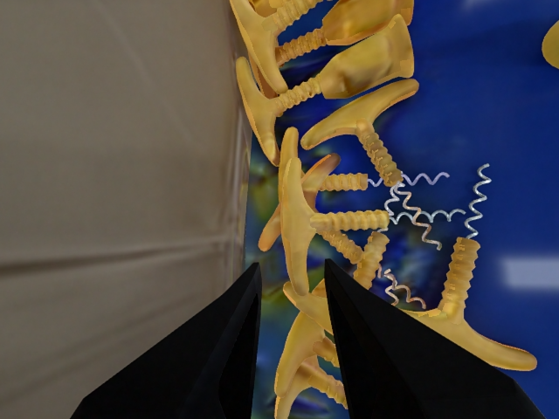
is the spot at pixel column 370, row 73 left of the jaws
no

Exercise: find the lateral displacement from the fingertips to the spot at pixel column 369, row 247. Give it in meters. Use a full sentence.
Compared with the fingertips, the spot at pixel column 369, row 247 sits off to the side by 0.046 meters to the right.

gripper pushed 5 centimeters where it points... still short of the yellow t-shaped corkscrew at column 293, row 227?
no

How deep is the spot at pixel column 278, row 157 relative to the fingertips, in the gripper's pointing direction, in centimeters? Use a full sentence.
In the gripper's forward direction, the gap from the tips to the spot at pixel column 278, row 157 measures 8.5 centimeters.

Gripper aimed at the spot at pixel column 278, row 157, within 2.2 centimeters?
no

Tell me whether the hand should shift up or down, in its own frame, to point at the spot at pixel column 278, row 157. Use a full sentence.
In the gripper frame, the vertical direction toward the spot at pixel column 278, row 157 is up.

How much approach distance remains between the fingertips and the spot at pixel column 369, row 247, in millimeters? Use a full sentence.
To be level with the spot at pixel column 369, row 247, the gripper must still advance 21 millimeters.

